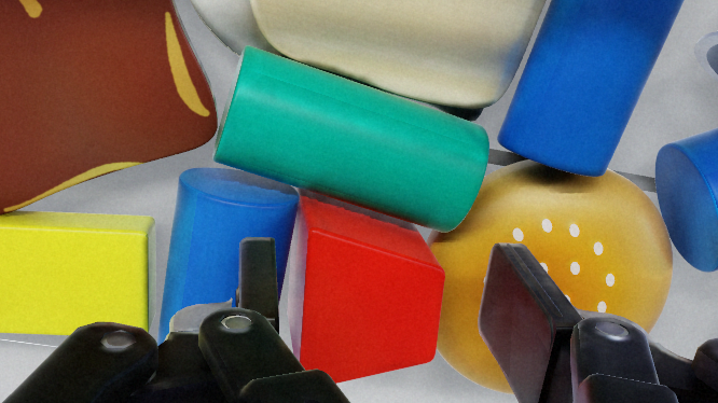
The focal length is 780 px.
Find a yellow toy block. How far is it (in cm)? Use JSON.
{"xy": [51, 256], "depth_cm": 19.3}
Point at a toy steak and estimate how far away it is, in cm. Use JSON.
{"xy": [70, 0], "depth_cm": 17.7}
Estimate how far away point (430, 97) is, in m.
0.19
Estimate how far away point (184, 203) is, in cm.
18.3
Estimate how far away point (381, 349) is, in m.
0.18
